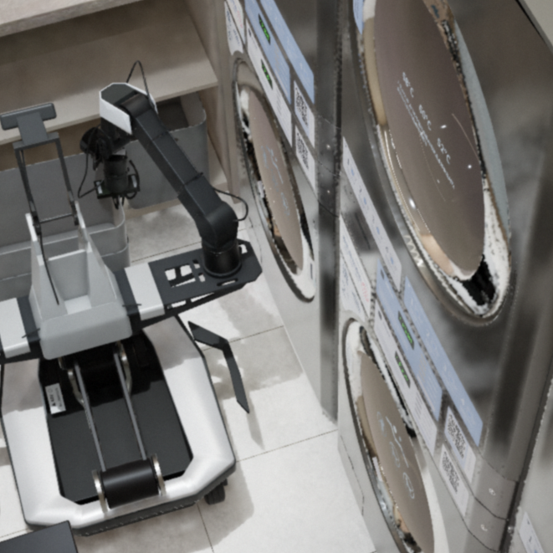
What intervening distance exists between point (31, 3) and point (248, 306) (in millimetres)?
997

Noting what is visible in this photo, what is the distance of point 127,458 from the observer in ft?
10.285

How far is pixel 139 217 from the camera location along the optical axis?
12.343ft

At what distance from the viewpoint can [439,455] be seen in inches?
91.03

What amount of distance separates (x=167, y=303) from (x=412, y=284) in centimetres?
97.0

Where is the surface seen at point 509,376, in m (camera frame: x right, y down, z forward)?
(0.315, 0.134, 1.848)

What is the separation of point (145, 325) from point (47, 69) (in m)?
0.814

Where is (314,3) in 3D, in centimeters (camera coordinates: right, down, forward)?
(6.3, -45.0, 226.6)

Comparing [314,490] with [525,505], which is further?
[314,490]

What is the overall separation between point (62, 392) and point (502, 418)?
60.58 inches

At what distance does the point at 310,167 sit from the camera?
2660 mm

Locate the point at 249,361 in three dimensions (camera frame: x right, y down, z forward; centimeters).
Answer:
(-6.8, 21.7, 349.0)

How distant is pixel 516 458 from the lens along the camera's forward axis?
1.992 m

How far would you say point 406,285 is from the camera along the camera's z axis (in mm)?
2188

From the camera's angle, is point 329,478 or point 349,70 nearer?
point 349,70

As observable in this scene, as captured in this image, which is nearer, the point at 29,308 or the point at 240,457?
the point at 29,308

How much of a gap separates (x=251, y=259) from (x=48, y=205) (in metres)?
0.685

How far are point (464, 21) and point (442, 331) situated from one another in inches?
23.99

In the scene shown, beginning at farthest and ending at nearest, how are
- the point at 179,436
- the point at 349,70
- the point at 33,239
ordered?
the point at 179,436 > the point at 33,239 > the point at 349,70

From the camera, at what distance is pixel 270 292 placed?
355.8 cm

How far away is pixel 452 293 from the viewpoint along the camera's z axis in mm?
1973

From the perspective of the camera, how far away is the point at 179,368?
126.04 inches

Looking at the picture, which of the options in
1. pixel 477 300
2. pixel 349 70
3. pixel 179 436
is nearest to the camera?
pixel 477 300
